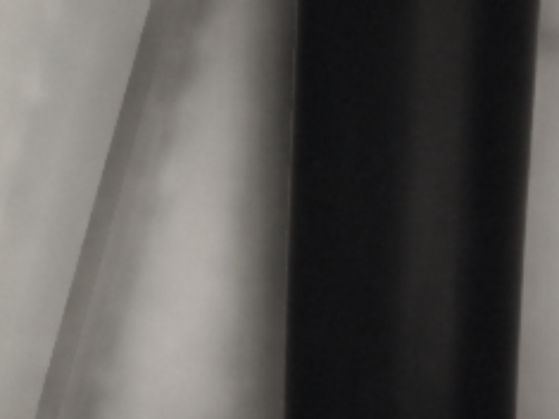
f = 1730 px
Q: How much distance separates the camera from pixel (241,63)? In cm, please.
A: 20.1 centimetres
Q: How much distance separates the camera from pixel (507,179)? In cm, please.
A: 18.2 centimetres
Q: How much distance separates the camera from pixel (48,282)? In cm, please.
A: 18.2 centimetres
Q: How much distance separates the camera from pixel (181,286)? In cm, please.
A: 20.5 centimetres
Q: How much distance separates the camera from pixel (253,120)? In cm, please.
A: 20.2 centimetres
Q: How much distance separates the camera from pixel (400,398)? In cm, please.
A: 17.9 centimetres
Q: Give me the range from the camera to pixel (93,165). In cm, please.
A: 18.0 centimetres
Q: Length of the straight line joining pixel (93,165) and pixel (507,179)? In cm, please.
A: 4.3 centimetres
